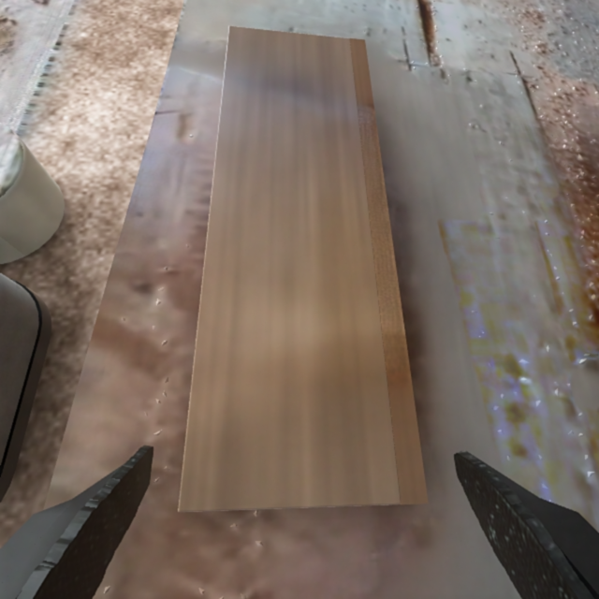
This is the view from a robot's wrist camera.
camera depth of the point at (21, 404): 74 cm
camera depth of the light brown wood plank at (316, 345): 13 cm
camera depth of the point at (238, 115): 17 cm
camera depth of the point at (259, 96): 18 cm
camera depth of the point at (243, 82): 18 cm
